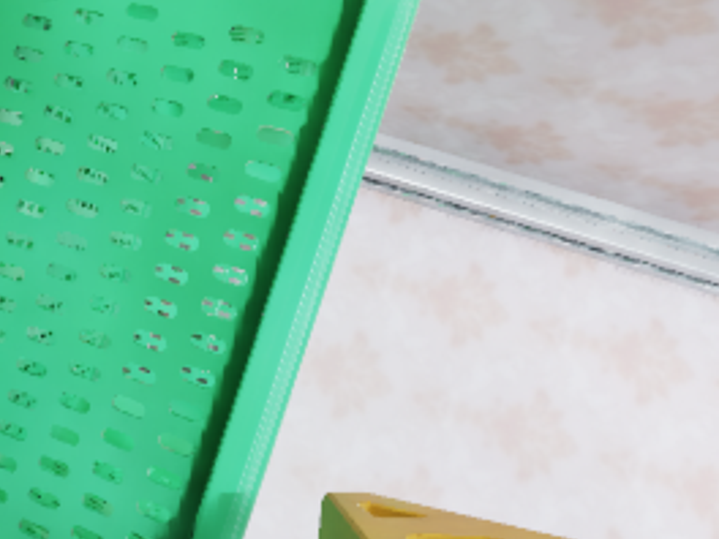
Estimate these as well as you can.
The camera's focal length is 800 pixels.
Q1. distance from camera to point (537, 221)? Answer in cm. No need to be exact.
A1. 57 centimetres

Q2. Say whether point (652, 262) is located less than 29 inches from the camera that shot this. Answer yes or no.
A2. yes

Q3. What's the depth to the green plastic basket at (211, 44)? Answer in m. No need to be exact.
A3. 0.17 metres

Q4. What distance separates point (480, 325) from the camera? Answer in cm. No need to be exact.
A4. 58 centimetres

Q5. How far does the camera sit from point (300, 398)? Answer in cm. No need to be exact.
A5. 54 centimetres

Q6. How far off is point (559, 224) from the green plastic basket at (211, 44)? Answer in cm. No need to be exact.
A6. 43 centimetres

